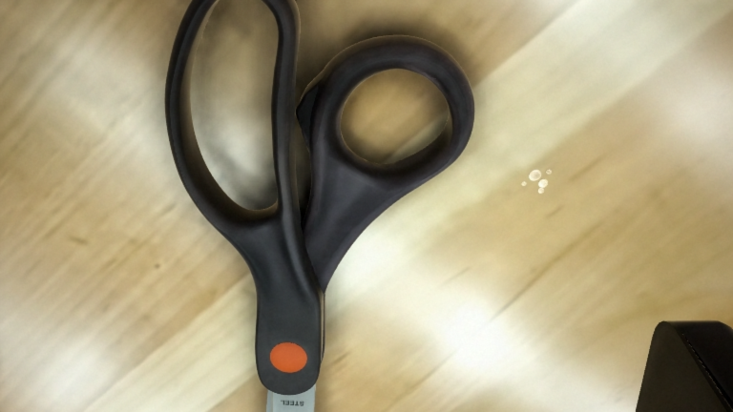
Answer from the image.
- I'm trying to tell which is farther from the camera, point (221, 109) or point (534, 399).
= point (534, 399)
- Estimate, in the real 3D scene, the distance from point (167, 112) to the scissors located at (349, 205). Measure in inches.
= 1.9
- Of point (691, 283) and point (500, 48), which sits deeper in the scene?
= point (691, 283)
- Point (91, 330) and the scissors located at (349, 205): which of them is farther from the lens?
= point (91, 330)
